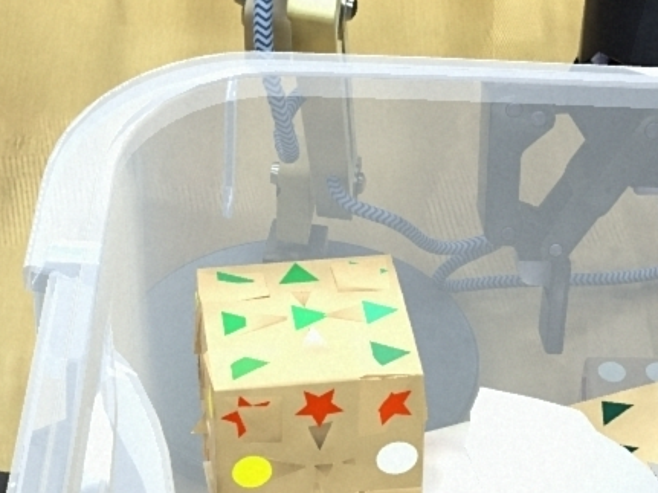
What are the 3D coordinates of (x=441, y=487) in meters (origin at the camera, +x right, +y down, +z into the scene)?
(0.032, 0.068, 0.589)

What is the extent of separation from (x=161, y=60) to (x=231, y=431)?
50.4 cm

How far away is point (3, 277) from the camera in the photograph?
904 mm

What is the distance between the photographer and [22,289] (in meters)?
0.899

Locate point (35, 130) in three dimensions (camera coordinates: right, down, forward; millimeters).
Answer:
(-137, -54, 979)

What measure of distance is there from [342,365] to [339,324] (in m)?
0.018

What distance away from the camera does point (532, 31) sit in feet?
3.467

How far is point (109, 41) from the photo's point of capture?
1032 millimetres

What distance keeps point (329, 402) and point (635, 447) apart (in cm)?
10.8

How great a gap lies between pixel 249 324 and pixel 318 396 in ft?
0.101

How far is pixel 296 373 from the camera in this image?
0.540m

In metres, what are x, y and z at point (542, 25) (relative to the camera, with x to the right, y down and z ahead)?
(0.108, -0.112, 1.061)

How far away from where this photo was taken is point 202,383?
0.567m

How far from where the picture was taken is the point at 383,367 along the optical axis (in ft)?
1.776

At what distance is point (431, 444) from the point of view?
1.978 feet

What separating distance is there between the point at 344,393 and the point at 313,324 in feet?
0.083

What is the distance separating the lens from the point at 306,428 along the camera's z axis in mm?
545

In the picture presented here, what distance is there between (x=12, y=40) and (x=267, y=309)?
1.642ft
